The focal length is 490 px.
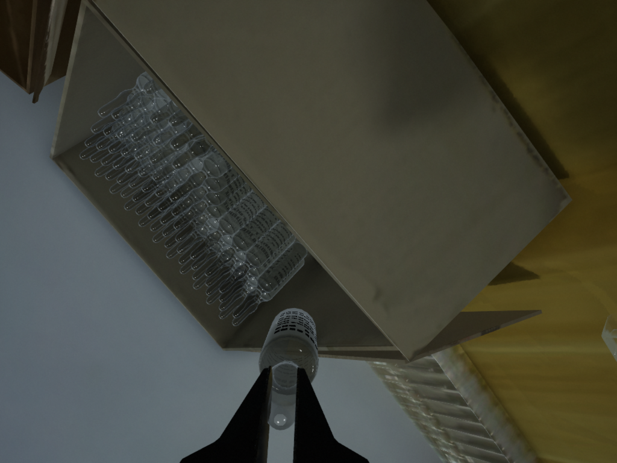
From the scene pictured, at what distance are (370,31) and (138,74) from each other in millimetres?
203

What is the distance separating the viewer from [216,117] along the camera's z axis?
200 millimetres

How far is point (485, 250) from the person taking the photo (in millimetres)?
228

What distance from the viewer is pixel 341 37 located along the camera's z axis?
0.21 metres

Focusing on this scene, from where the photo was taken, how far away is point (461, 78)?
22.1cm

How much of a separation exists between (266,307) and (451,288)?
0.27 m

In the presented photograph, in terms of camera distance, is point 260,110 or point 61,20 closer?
point 260,110

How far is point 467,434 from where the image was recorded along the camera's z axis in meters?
0.45

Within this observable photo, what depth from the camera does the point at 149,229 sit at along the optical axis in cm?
44.5

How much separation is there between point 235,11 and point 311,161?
0.07 metres

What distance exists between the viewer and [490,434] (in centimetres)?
41.7

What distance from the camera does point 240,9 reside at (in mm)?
199

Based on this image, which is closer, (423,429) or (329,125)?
(329,125)

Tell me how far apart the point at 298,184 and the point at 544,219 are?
12.1 cm

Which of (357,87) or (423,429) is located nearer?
(357,87)

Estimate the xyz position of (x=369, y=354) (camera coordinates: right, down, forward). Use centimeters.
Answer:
(3.4, 7.0, 27.8)

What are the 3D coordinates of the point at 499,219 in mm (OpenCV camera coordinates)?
(89, -6, 229)
